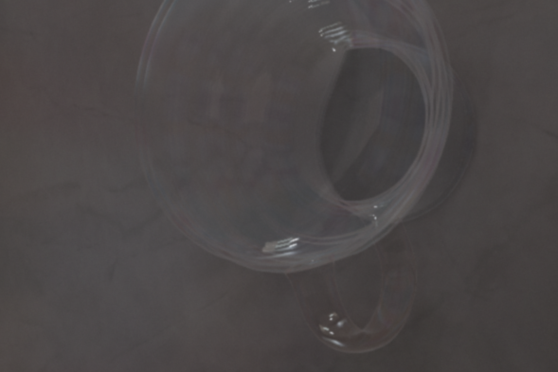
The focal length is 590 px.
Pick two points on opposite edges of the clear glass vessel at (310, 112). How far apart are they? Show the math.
Real size ≈ 12.3 cm
Edges: (164, 0), (433, 208)
Size in the image = √((433 - 164)² + (208 - 0)²) = 340 px
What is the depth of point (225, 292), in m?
0.30
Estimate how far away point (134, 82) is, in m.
0.34
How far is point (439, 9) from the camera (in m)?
0.24
